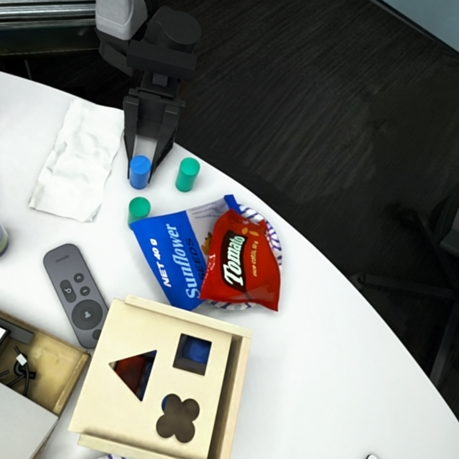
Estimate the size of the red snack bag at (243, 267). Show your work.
Physical size ≈ 11.5 cm
Opposite edges: (238, 303), (251, 221)
Size in the image = √((251 - 238)² + (303 - 221)²) = 83 px
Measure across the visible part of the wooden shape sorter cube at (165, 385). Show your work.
Physical size ≈ 15.2 cm
Opposite edges: (89, 366), (239, 405)
Size in the image = √((239 - 89)² + (405 - 366)²) = 155 px
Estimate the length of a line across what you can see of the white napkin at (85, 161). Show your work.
Physical size ≈ 9.2 cm
Opposite edges: (51, 150), (110, 170)
Size in the image = √((110 - 51)² + (170 - 150)²) = 62 px
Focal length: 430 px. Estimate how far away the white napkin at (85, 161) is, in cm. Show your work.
Depth = focal length × physical size / size in the image = 430 × 9.2 / 62 = 63.8 cm
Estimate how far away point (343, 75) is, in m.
1.95
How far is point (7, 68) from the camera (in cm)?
125.3
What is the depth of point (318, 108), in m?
1.84
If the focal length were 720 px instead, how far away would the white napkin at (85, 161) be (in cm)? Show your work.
Depth = focal length × physical size / size in the image = 720 × 9.2 / 62 = 106.8 cm
